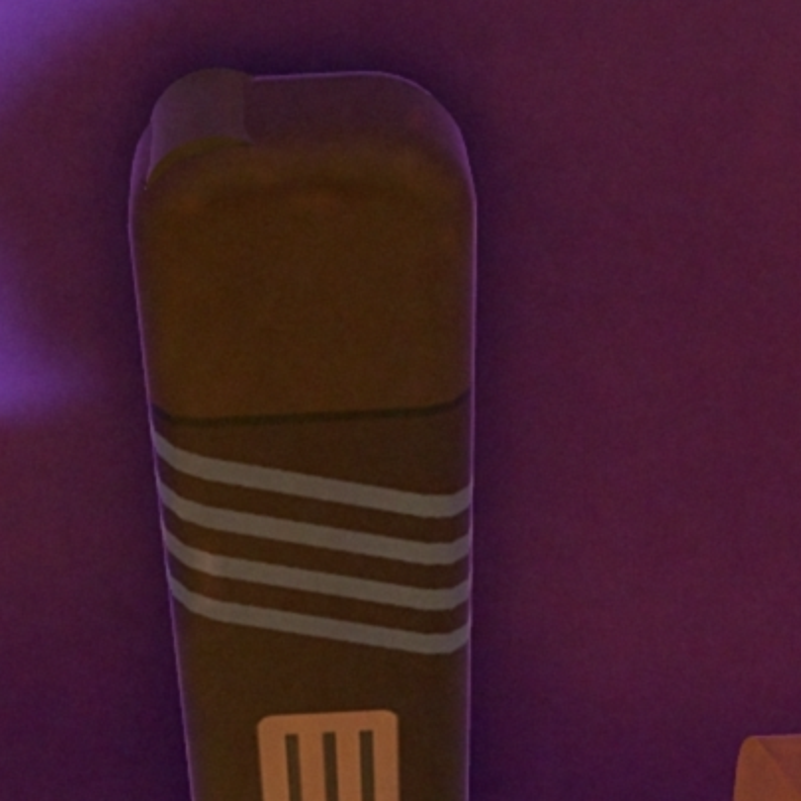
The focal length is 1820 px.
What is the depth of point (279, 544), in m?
0.121
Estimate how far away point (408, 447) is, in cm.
11.7
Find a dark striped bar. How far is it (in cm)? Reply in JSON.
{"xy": [287, 279], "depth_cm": 11.0}
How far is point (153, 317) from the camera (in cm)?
11.2
